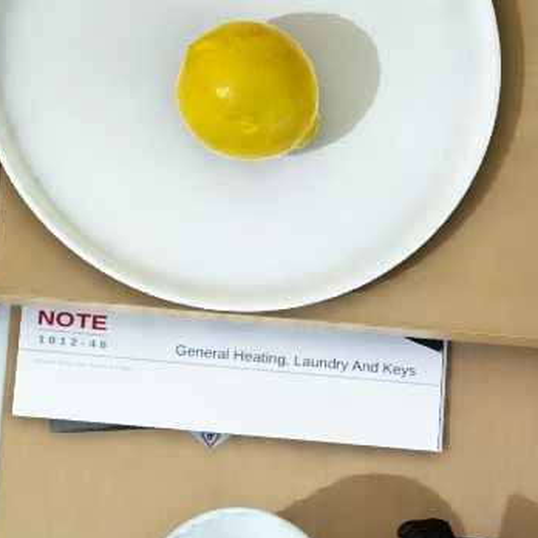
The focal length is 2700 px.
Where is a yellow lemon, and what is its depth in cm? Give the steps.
Pixel: (268, 78)
Edge pixels: (176, 90), (318, 90)
Apparent size = 318 − 176 = 142 px
Real size ≈ 6.9 cm
Distance from the camera = focal length × real size / apparent size = 2700 × 6.9 / 142 = 131.2 cm
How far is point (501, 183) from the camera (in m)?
1.37
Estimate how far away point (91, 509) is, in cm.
134.9
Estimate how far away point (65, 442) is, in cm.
135.5
